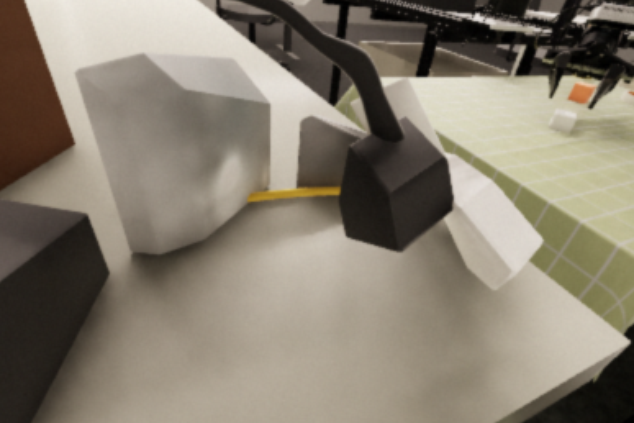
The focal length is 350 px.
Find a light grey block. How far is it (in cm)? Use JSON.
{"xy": [199, 174], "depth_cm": 14.5}
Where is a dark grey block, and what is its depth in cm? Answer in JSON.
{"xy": [433, 187], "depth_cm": 9.5}
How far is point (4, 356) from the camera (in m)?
0.09
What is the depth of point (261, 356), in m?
0.12
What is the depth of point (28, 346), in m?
0.10
